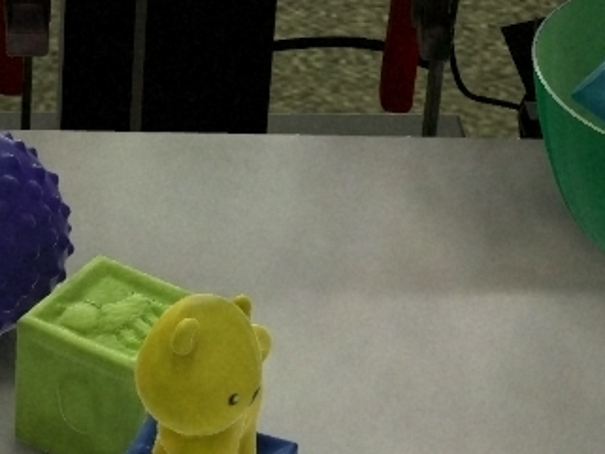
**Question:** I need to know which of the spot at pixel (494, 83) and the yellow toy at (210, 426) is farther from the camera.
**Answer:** That's the spot at pixel (494, 83).

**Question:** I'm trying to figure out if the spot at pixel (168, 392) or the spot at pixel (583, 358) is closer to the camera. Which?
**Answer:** It's the spot at pixel (168, 392).

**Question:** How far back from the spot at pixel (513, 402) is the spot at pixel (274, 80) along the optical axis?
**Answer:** That's about 141 centimeters.

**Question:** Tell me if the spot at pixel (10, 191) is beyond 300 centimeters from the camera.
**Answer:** no

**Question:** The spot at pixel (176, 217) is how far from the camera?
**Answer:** The camera is 130 centimeters from the spot at pixel (176, 217).

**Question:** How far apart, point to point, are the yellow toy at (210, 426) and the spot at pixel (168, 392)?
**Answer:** About 2 centimeters apart.

